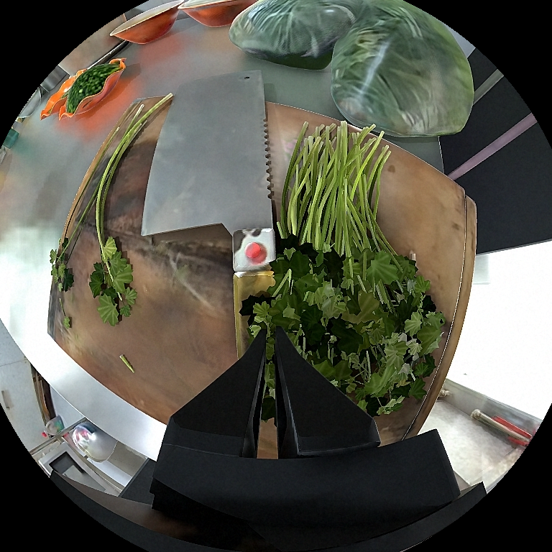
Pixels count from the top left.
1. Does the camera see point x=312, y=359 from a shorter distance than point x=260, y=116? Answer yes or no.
yes
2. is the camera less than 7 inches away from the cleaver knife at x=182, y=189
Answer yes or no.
yes
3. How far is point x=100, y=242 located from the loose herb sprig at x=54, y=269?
roughly 3.5 inches
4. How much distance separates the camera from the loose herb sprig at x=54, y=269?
roughly 5.2 inches
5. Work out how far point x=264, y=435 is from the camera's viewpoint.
roughly 5.1 inches
